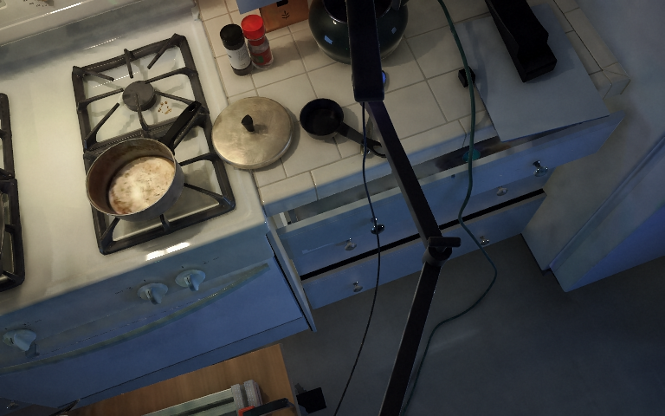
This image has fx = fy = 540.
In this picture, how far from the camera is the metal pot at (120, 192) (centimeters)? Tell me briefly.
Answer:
The depth of the metal pot at (120, 192) is 100.7 cm.
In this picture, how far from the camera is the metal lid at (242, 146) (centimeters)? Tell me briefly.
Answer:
The depth of the metal lid at (242, 146) is 103.1 cm.
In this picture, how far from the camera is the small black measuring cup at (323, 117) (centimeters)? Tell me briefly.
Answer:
The depth of the small black measuring cup at (323, 117) is 106.8 cm.
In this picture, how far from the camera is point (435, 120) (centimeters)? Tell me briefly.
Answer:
The depth of point (435, 120) is 105.1 cm.
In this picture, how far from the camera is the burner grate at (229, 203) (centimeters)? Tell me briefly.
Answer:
The depth of the burner grate at (229, 203) is 99.8 cm.
